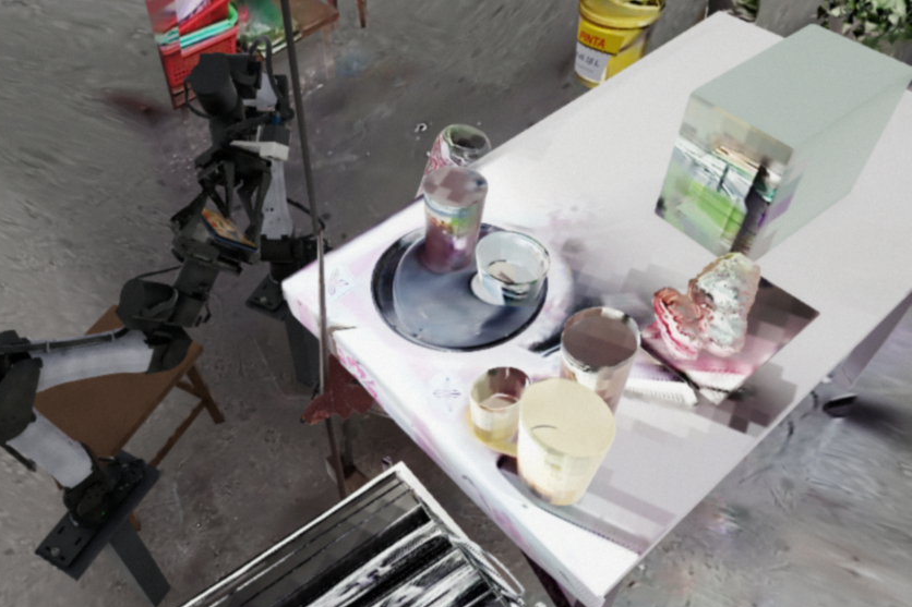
Query: Which has the larger depth value, the cream cylindrical container @ (558, 415) or the round tray @ (432, 292)?
Result: the round tray
Query: Estimate the camera's range to the box. Round it.
Result: about 1.1m
Query: The yellow bucket and the smartphone: which is further from the camera?
Result: the yellow bucket
Query: how wide the cream cylindrical container @ (558, 415) is? Round it.
Result: about 0.1m
